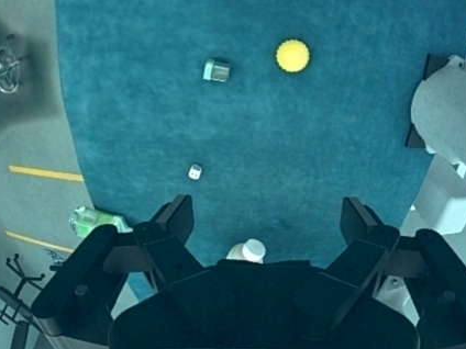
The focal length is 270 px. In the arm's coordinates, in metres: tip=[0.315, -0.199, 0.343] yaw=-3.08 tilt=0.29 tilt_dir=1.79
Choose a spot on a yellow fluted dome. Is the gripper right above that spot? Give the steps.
Yellow fluted dome: pixel (292, 59)
Going straight down, the gripper lands at: (260, 84)
Gap right in the image ≈ 0.043 m
Gap up in the image ≈ 0.042 m
Image right, in the arm's axes = (cos(yaw), sin(yaw)) = (cos(-3.08), sin(-3.08)) = (-0.998, -0.062)
Image up, in the arm's axes = (-sin(yaw), cos(yaw)) = (0.062, -0.998)
Move = gap right × image right + gap up × image up = 0.043 × (-0.998, -0.062) + 0.042 × (0.062, -0.998) = (-0.040, -0.045) m
Target = tip + move = (0.315, -0.199) + (-0.040, -0.045) = (0.275, -0.244) m
Length of the move = √((-0.040)² + (-0.045)²) = 0.060 m
Lined up (within 0.02 m)? 0.060 ≥ 0.02, so no
